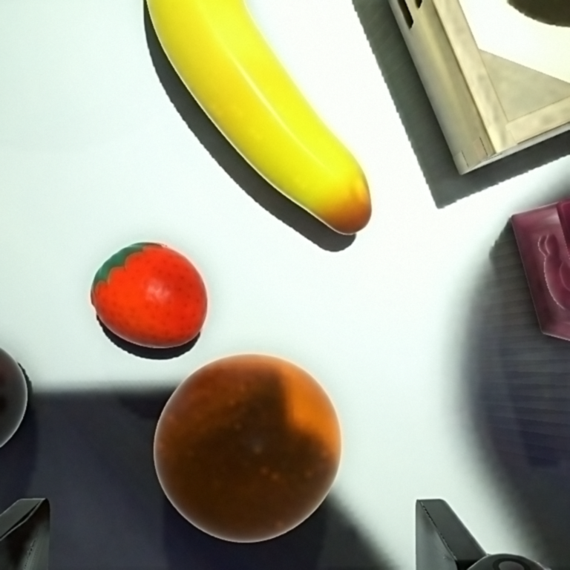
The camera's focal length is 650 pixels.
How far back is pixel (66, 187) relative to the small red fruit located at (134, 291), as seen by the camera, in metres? 0.043 meters
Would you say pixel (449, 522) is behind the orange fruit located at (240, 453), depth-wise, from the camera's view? no
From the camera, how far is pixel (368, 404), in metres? 0.282 meters
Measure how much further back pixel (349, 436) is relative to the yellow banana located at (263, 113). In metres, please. 0.043 meters
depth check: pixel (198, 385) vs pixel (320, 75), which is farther pixel (320, 75)
